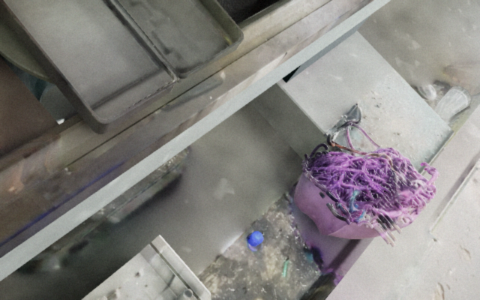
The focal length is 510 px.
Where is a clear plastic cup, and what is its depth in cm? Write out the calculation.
Pixel: (457, 97)
Edge pixels: (447, 92), (458, 111)
Size in pixels = √((458 − 447)² + (111 − 92)²) = 22 px
Physical size ≈ 6.6 cm
Depth = focal length × physical size ÷ size in pixels = 510 × 6.6 ÷ 22 = 153.0 cm
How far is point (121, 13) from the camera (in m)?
0.576
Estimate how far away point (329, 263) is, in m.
1.115
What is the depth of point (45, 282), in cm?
87.3
